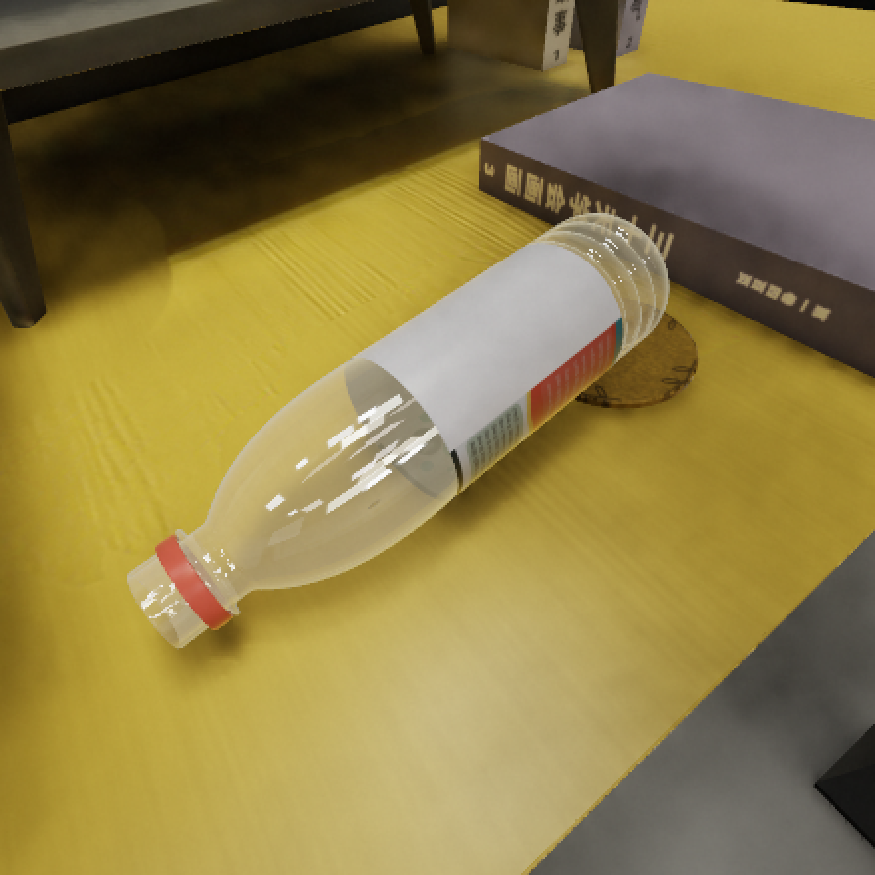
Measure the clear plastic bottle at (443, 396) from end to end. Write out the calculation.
True size ≈ 21.5 cm
Opposite edges: (148, 618), (652, 240)
Size in the image = √((652 − 148)² + (618 − 240)²) = 630 px
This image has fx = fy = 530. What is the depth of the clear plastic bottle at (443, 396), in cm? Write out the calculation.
Depth = focal length × true size / size in the image = 530 × 21.5 / 630 = 18.1 cm
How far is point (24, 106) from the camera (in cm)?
59.9
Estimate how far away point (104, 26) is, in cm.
24.1
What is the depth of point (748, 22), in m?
0.588
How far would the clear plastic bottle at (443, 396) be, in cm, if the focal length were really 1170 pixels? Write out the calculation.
Depth = focal length × true size / size in the image = 1170 × 21.5 / 630 = 39.9 cm
